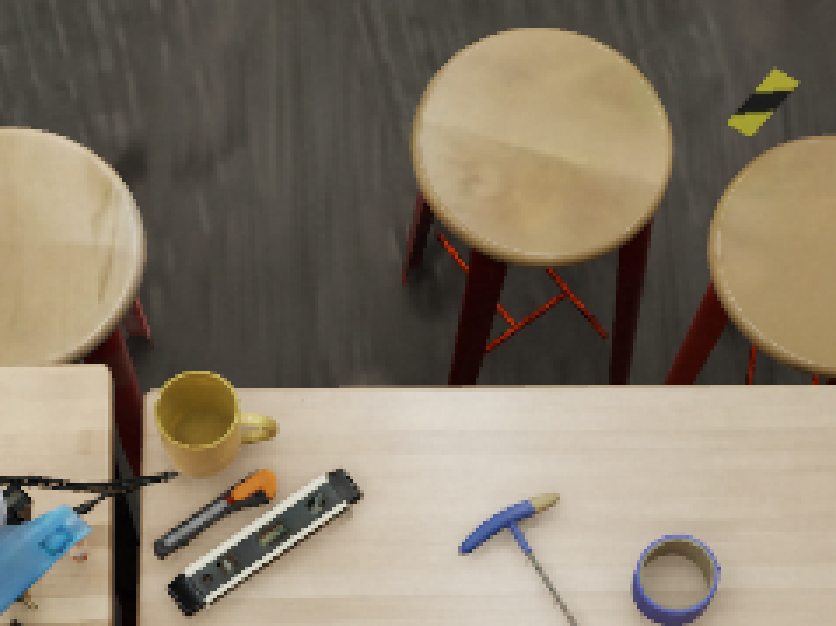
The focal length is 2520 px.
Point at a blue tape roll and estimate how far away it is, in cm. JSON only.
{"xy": [701, 554], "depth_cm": 269.3}
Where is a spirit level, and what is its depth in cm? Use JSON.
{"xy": [190, 596], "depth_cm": 263.3}
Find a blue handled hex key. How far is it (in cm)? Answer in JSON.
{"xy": [487, 529], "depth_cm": 269.4}
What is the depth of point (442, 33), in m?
4.025
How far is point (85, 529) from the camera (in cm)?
245.5
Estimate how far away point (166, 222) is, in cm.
385.2
